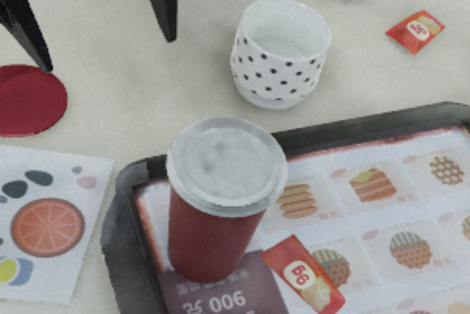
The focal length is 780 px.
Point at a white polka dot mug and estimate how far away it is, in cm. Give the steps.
Position in the image: (286, 67)
Opposite edges: (260, 105), (295, 1)
Span in pixels = √((295 − 260)² + (105 − 1)²) = 110 px
Physical span ≈ 11.2 cm
Distance from the camera = focal length × physical span ÷ span in pixels = 780 × 11.2 ÷ 110 = 79.4 cm
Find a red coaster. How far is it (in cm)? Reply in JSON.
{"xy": [17, 108], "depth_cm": 71.4}
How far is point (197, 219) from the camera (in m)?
0.563
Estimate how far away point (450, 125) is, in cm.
84.0
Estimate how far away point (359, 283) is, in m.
0.669
